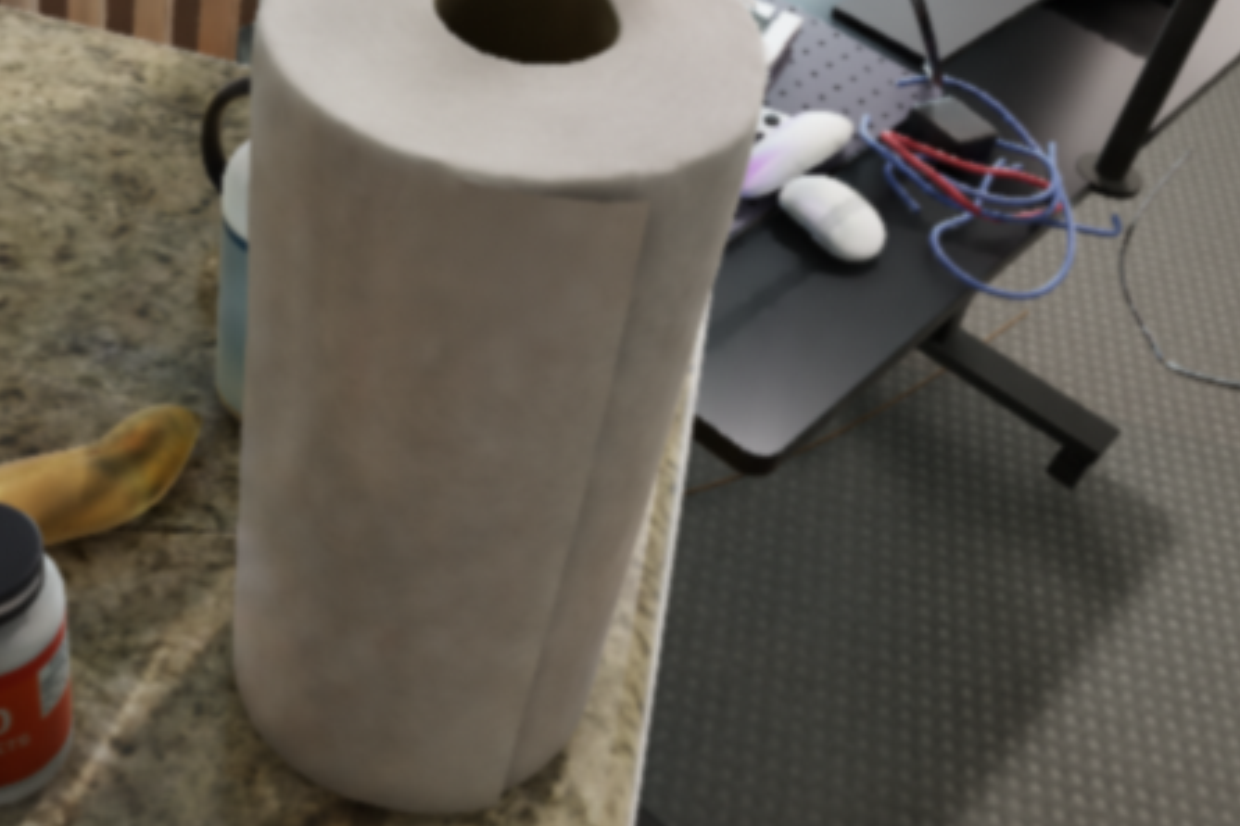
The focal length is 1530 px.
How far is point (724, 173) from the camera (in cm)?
38.2
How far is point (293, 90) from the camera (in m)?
0.36
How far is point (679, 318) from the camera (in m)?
0.41
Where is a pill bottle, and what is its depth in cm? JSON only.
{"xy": [9, 696], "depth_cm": 47.3}
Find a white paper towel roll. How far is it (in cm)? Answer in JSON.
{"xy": [465, 207], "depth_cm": 35.8}
